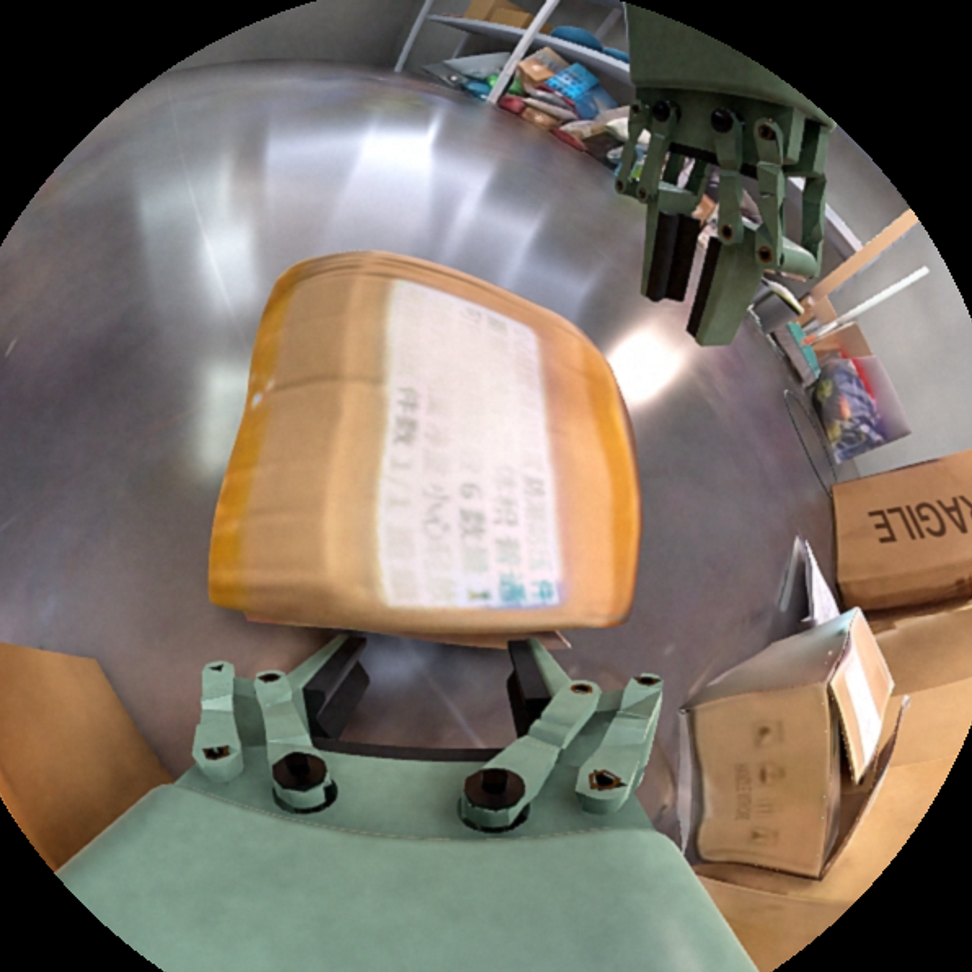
Q1. Should you shift left or right to be lined up with pixel (662,398)?
[A] right
[B] left
A1. [A] right

Q2. Figure out the distance from the fingertips to pixel (263,265).
[A] 100.8 cm
[B] 69.9 cm
[C] 48.5 cm
[D] 33.6 cm
A2. [D] 33.6 cm

Q3. At what distance from the camera does pixel (662,398) appear?
[A] 174.3 cm
[B] 37.9 cm
[C] 81.3 cm
A3. [B] 37.9 cm

Q4. I'm teleoperating. How do I nudge the gripper in its own frame to get to pixel (777,695)?
[A] 22.4 cm to the right; 6.1 cm up; 2.0 cm forward
[B] 22.4 cm to the left; 6.1 cm up; 2.0 cm forward
[C] 22.4 cm to the right; 6.1 cm down; 2.0 cm forward
[D] 22.4 cm to the left; 6.1 cm down; 2.0 cm forward
A4. [C] 22.4 cm to the right; 6.1 cm down; 2.0 cm forward

Q5. To center the gripper's aim on pixel (662,398), which vertical direction in the camera picture?
[A] up
[B] down
A5. [A] up

